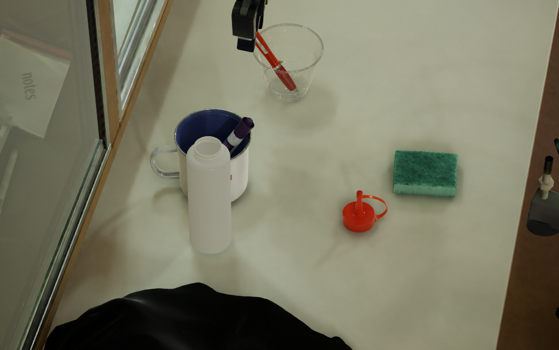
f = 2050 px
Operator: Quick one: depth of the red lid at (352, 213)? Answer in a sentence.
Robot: The red lid at (352, 213) sits about 2.60 m away.
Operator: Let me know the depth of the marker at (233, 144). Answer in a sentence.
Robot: I'd say 2.59 m.
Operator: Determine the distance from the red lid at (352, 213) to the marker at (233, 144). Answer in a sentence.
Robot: My estimate is 0.17 m.
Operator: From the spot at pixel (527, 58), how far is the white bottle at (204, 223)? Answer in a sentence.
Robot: I get 0.57 m.
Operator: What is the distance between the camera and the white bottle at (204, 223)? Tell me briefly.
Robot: Estimated at 2.52 m.
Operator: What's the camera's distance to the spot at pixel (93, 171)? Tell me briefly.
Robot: Depth: 2.50 m.
